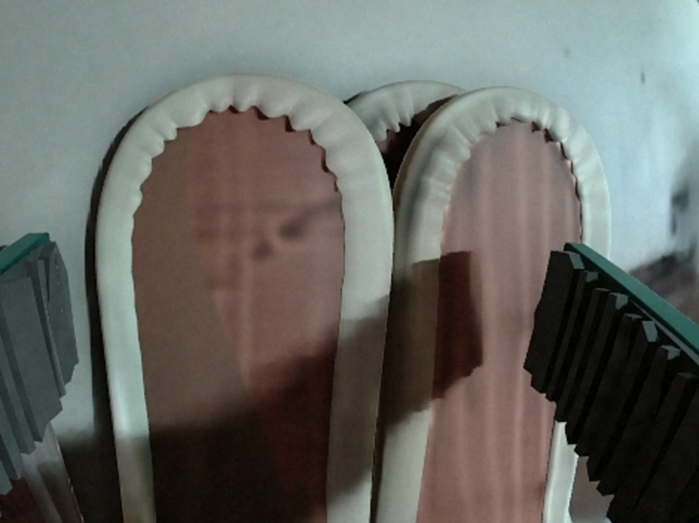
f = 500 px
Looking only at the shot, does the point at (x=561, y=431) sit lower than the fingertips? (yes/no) Yes
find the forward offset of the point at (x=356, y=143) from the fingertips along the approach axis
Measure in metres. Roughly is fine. 0.02 m
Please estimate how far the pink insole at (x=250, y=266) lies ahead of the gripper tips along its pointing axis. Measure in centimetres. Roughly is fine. 1 cm
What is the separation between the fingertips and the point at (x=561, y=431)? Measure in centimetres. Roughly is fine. 7 cm
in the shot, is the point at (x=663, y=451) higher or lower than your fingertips Lower
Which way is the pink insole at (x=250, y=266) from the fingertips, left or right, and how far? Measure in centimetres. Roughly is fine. Left: 1 cm
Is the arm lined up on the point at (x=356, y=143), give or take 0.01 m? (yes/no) No
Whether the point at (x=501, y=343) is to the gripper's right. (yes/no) Yes
